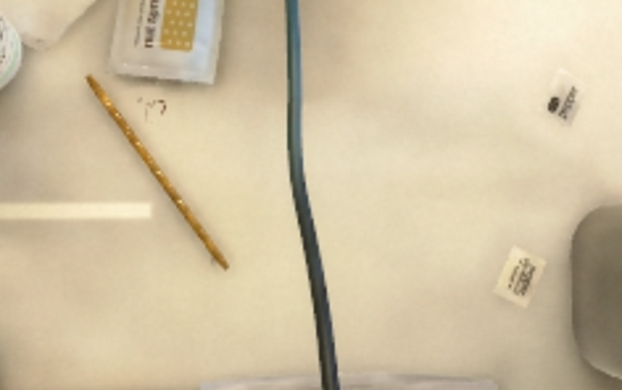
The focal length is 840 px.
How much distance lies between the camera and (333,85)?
0.604 meters

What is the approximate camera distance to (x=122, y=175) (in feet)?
1.964

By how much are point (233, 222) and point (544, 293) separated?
22.6cm

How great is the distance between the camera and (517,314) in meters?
0.596

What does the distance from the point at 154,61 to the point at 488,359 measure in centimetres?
31.3

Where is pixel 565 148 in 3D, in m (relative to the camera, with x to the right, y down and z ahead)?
(0.187, -0.033, 0.603)

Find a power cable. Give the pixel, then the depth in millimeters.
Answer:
(317, 272), 430 millimeters

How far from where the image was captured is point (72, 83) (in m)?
0.602

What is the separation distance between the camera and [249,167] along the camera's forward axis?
600mm

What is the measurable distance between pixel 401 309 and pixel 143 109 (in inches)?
8.99

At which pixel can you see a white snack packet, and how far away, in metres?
(156,30), 0.593 metres

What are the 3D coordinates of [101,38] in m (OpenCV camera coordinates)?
(-0.147, -0.111, 0.604)

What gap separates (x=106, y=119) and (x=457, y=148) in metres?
0.247

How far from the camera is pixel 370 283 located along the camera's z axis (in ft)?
1.956

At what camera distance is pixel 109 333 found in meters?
0.593

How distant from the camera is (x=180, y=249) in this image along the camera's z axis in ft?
1.956
